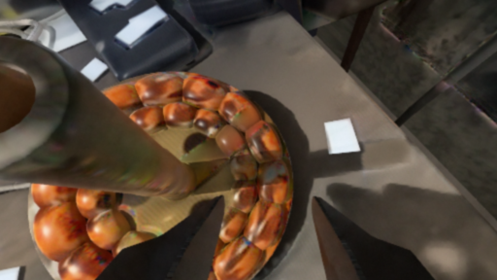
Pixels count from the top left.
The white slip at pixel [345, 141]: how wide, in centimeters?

2.1 cm

